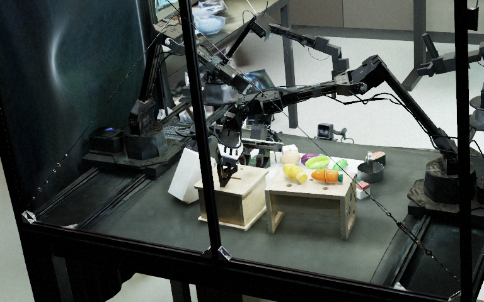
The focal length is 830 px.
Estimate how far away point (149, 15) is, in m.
2.711
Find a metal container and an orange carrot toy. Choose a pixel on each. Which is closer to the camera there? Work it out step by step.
Metal container: pixel (374, 178), depth ≈ 232.7 cm
Orange carrot toy: pixel (329, 178), depth ≈ 206.7 cm
Compare the depths: 206.7 < 232.7
Answer: orange carrot toy
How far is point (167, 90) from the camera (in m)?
3.001
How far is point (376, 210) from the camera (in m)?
2.198
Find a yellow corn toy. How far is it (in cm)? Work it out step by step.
Pixel: (300, 177)
Edge pixels: (290, 168), (304, 182)
Apparent size = √((304 − 290)² + (182 − 168)²) = 20 px
Actual size ≈ 4.9 cm
Depth = focal length × actual size / apparent size = 830 × 4.9 / 20 = 203.4 cm
